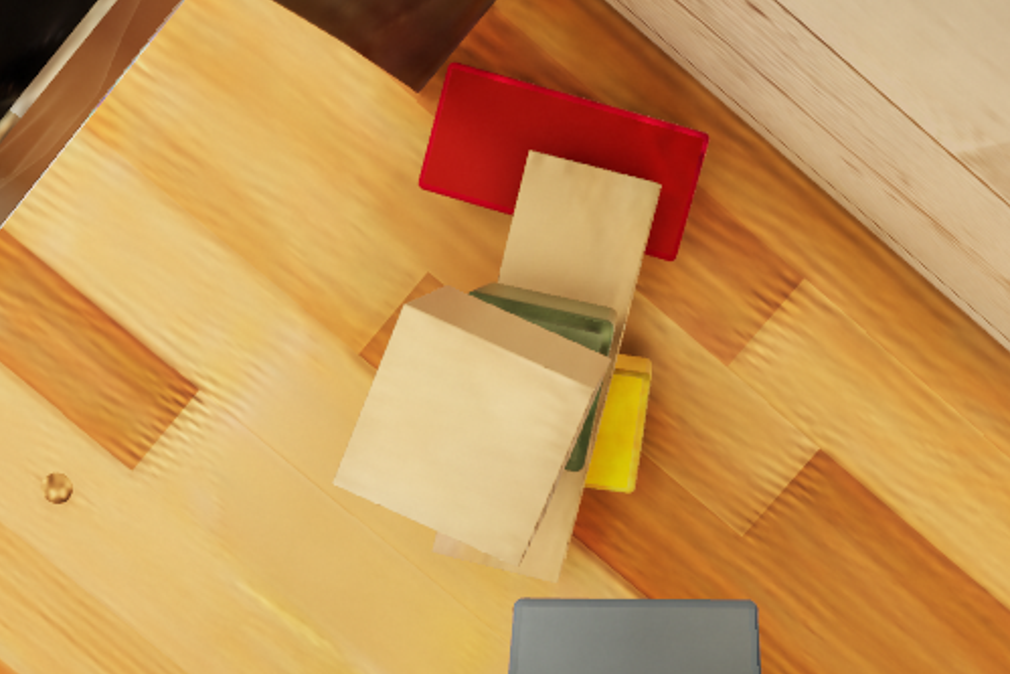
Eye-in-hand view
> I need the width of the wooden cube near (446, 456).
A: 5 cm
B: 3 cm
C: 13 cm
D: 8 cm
B
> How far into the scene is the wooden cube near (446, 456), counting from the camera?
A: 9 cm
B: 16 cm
B
